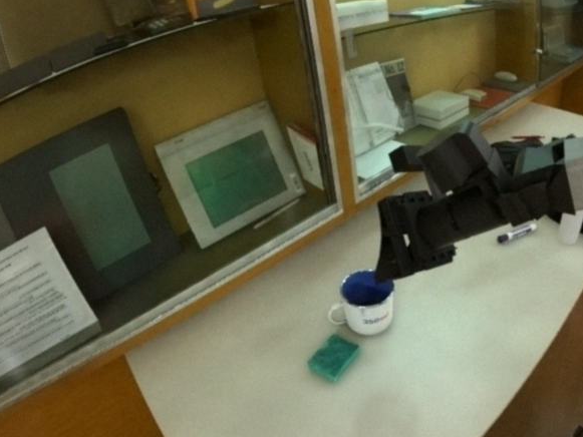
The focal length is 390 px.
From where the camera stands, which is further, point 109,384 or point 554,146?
point 109,384

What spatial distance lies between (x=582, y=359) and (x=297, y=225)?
135.3cm

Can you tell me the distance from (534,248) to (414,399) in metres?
0.478

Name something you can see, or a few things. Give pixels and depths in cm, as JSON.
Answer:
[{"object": "green sponge", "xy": [328, 365], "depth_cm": 63.4}]

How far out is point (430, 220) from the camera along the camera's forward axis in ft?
1.409

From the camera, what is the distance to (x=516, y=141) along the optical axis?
1.190m

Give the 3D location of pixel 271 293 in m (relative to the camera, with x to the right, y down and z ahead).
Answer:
(-0.044, 0.163, 0.836)

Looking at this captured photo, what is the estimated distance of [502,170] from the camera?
36.8cm

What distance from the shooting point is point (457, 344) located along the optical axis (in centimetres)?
63.0

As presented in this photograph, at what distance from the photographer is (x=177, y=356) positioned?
0.727 metres

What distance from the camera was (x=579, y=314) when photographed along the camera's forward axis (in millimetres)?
1371

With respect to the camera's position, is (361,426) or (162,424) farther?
(162,424)

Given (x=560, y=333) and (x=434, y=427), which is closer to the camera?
(x=434, y=427)

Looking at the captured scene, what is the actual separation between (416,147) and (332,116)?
32.8 cm

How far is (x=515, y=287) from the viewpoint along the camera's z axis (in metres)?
0.701

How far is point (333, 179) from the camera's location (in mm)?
813

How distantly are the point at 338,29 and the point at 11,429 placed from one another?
1.364 metres

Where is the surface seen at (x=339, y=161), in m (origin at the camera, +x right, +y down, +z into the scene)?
(0.101, -0.119, 0.803)
